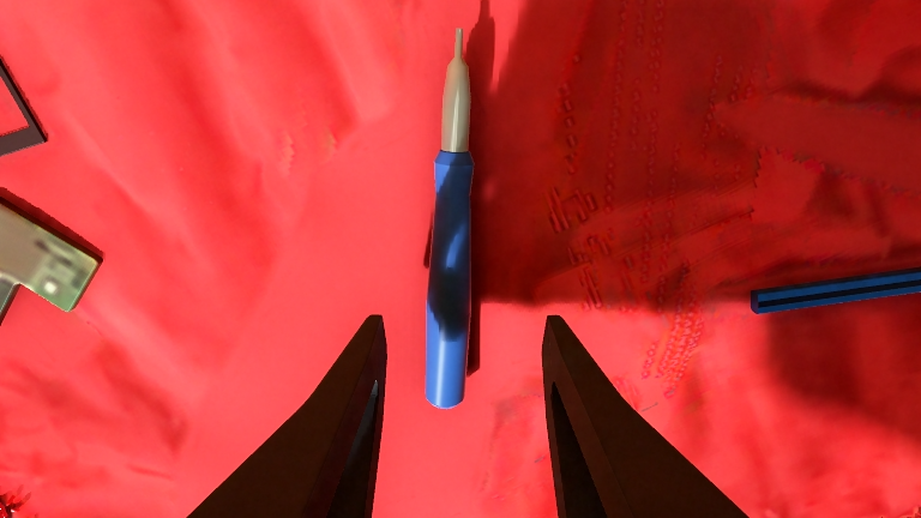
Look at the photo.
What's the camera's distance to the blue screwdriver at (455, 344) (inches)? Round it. 5 in
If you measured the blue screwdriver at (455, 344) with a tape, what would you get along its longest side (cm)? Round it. 9 cm
